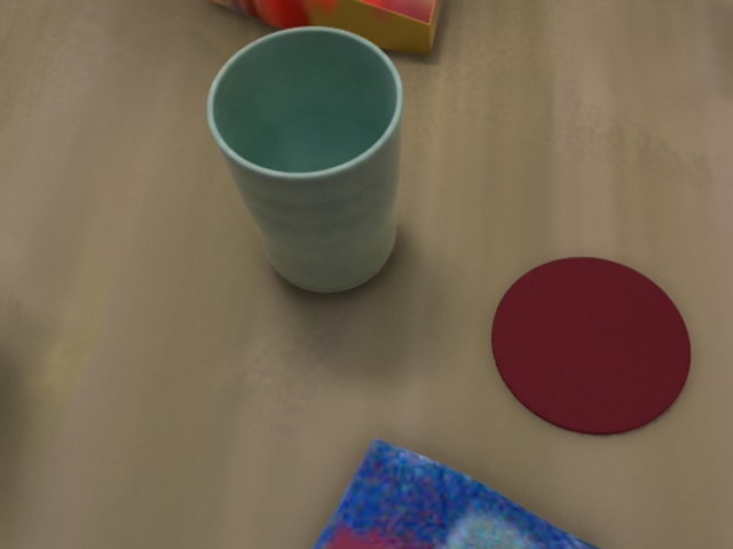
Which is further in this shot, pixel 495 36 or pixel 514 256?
pixel 495 36

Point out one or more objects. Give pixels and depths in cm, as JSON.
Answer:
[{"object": "light green cup", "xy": [318, 168], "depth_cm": 44.5}, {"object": "dark red round coaster", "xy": [584, 337], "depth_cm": 40.9}]

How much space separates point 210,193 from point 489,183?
0.149 m

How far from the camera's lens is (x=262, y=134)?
16.03 inches

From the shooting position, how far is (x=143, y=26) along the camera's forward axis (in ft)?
1.748

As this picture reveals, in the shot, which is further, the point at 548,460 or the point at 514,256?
the point at 514,256

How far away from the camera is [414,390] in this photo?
40.4 cm

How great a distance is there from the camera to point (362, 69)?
0.380 metres

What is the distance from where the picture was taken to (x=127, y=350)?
0.423 m

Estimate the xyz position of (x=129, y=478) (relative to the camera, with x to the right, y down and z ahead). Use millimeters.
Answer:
(-106, 92, 391)

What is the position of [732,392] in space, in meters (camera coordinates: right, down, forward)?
(0.166, 0.054, 0.394)

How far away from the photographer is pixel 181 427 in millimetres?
401

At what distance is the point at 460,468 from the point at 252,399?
0.101m

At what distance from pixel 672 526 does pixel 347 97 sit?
0.236m

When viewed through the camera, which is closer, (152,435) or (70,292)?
(152,435)

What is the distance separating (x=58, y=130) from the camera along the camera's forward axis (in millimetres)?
495

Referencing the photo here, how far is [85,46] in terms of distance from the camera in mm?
527

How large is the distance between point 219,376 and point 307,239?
85mm
